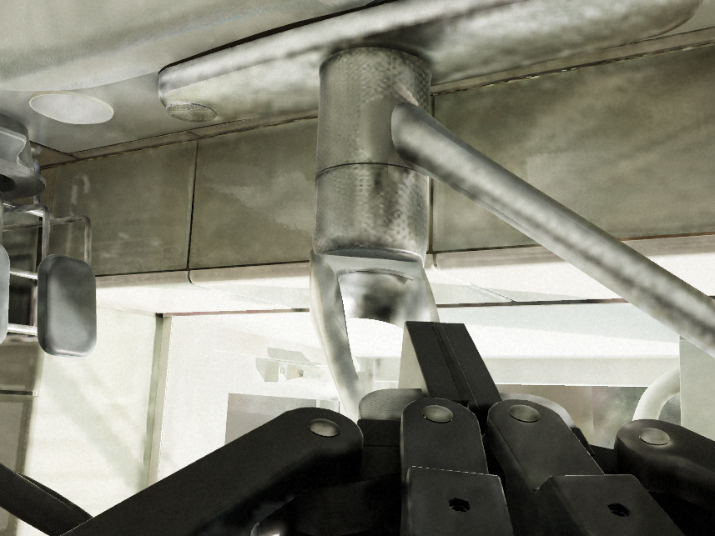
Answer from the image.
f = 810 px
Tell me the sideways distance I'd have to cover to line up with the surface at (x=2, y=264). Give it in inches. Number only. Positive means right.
-6.9
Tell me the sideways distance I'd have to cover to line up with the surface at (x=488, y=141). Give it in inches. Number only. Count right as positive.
2.6
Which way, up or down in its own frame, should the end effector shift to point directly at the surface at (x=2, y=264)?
down
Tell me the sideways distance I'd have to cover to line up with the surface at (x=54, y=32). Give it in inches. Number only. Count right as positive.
-5.7
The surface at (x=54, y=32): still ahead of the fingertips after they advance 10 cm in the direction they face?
yep
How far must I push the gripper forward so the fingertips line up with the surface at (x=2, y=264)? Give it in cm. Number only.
24.4
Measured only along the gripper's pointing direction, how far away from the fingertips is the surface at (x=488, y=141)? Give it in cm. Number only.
22.0
